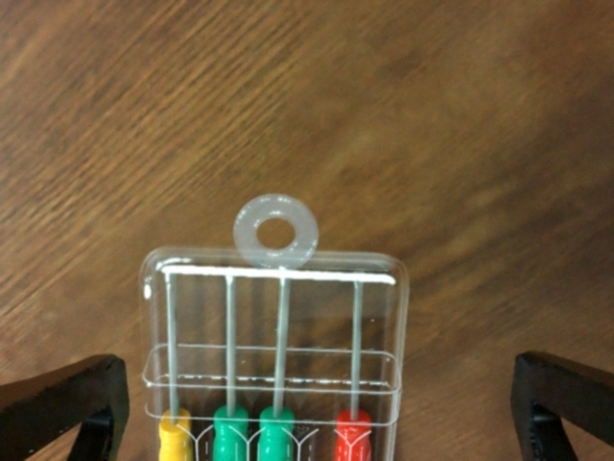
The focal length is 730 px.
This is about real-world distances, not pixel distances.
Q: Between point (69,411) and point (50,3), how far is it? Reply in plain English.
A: Approximately 95 millimetres.
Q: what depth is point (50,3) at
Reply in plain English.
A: Roughly 172 millimetres.
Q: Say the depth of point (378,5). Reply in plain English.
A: 172 millimetres, roughly.
